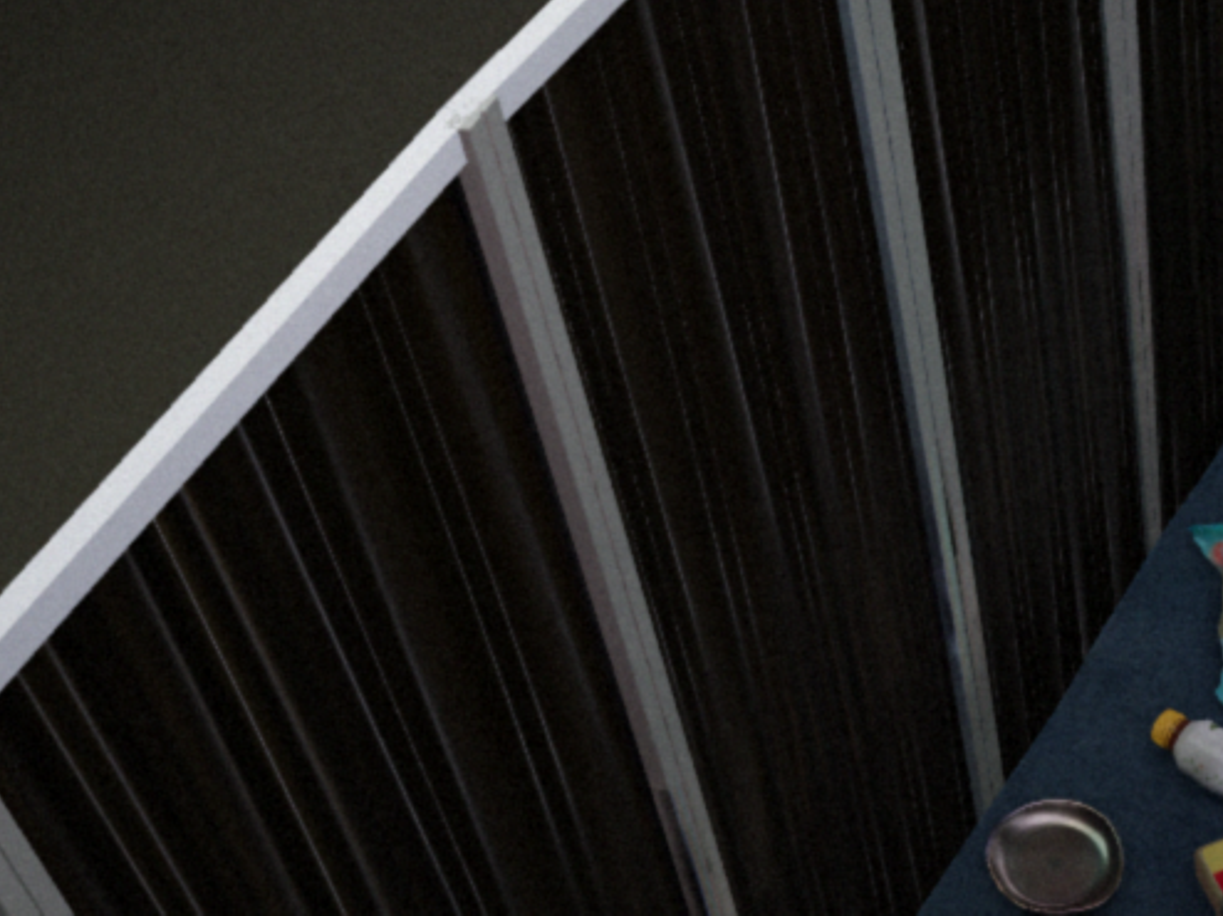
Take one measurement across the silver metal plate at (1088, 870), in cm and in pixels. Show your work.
Actual size ~ 13.8 cm
Edge pixels: (985, 856), (1123, 856)
Size in the image = 1123 - 985 = 138 px
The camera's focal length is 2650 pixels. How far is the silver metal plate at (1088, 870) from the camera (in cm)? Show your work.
Depth = focal length * actual size / size in the image = 2650 * 13.8 / 138 = 265.0 cm
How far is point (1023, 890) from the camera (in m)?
2.642
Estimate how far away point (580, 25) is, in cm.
200.1
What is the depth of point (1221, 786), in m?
2.650
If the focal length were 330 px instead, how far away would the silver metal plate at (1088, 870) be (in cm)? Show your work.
Depth = focal length * actual size / size in the image = 330 * 13.8 / 138 = 33.0 cm
